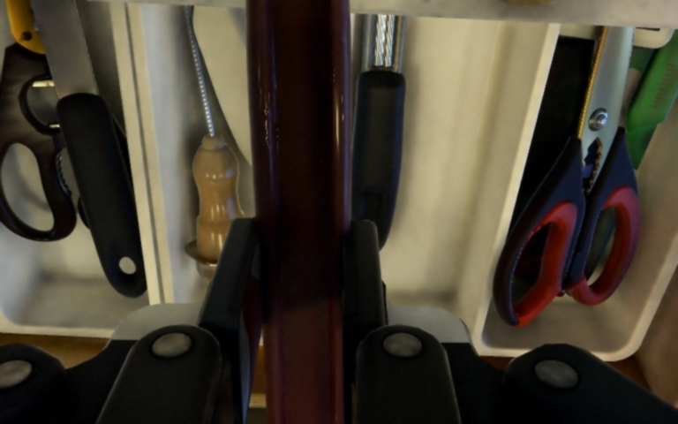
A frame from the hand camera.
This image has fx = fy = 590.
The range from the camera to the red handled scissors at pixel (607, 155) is 31 centimeters.
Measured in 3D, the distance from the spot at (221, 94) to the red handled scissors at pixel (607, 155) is 20 centimeters.
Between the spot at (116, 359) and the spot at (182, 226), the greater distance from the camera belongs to the spot at (182, 226).
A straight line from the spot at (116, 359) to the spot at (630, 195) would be 31 centimeters long.
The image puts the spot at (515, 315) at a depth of 33 centimeters.
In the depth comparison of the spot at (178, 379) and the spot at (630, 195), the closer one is the spot at (178, 379).
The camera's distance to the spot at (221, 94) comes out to 30 centimeters.
